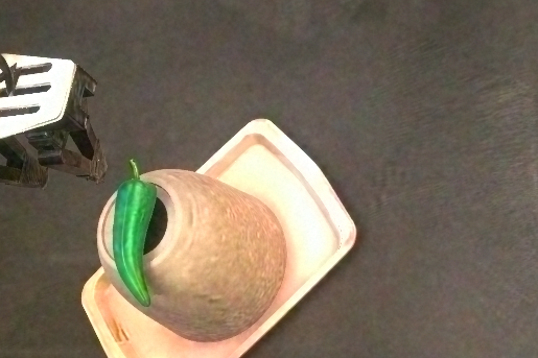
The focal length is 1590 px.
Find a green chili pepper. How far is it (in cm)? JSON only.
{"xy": [129, 244], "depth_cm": 113.2}
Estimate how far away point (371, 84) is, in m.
1.233
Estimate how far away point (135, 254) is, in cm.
113.2
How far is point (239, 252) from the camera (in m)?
1.168
